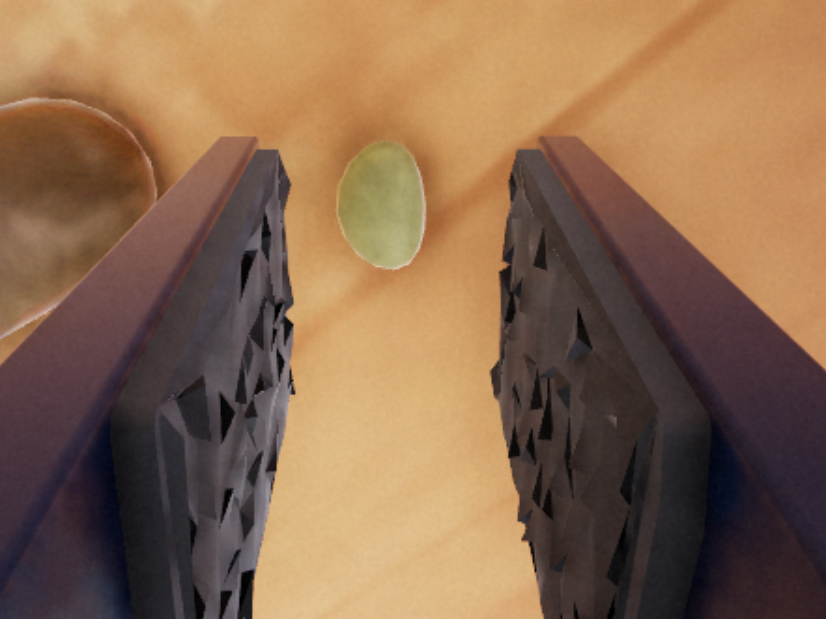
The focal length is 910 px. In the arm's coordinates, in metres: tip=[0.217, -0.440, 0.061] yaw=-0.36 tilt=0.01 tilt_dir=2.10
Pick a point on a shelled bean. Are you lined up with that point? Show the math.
Shelled bean: at (376, 197)
Going straight down, the gripper lands at: (395, 242)
Gap right in the picture ≈ -0.002 m
Gap up in the picture ≈ 0.006 m
Picture right, in the arm's axes = (cos(yaw), sin(yaw)) = (cos(-0.36), sin(-0.36)) = (0.936, -0.352)
Picture up, in the arm's axes = (-sin(yaw), cos(yaw)) = (0.352, 0.936)
Move = gap right * picture right + gap up * picture up = -0.002 * (0.936, -0.352) + 0.006 * (0.352, 0.936) = (0.000, 0.006) m
Target = tip + move = (0.217, -0.440) + (0.000, 0.006) = (0.217, -0.434) m
Distance to move = sqrt(0.000^2 + 0.006^2) = 0.006 m
Lined up (within 0.02 m)? 0.006 < 0.02, so yes
